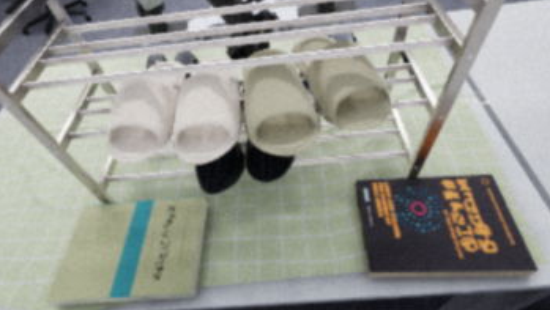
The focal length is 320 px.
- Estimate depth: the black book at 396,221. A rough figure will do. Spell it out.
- Fifty-seven centimetres
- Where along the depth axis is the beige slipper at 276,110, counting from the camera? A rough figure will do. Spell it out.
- Forty-six centimetres
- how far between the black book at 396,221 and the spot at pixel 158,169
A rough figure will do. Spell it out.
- Fifty-four centimetres
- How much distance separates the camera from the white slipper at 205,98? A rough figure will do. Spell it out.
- Forty-eight centimetres
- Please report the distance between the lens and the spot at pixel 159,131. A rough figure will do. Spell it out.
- Forty-nine centimetres
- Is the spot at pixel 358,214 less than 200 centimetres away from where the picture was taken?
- Yes
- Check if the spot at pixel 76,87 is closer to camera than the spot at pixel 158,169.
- No
